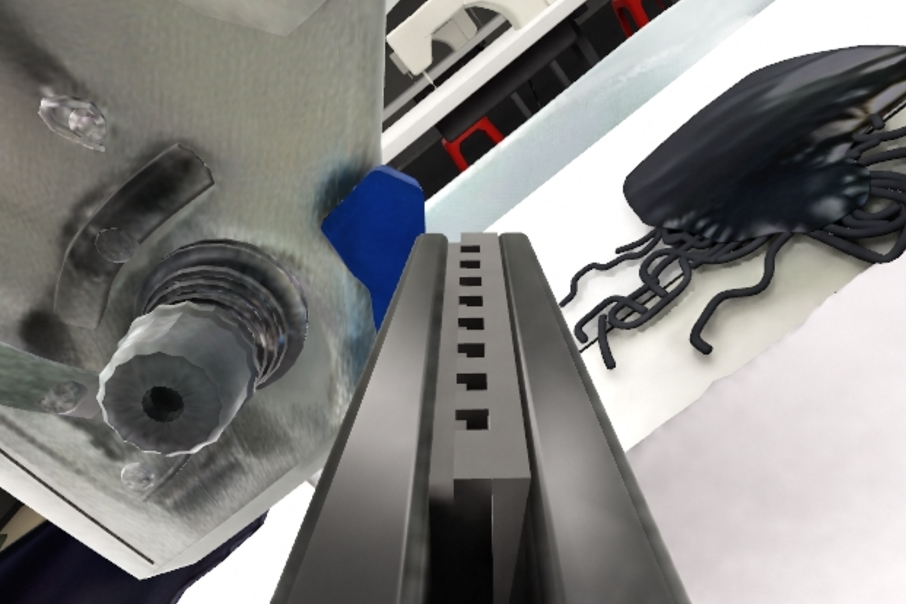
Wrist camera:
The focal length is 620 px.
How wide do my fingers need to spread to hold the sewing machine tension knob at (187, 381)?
0.7 in
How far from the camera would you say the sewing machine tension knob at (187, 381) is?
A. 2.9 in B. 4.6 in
A
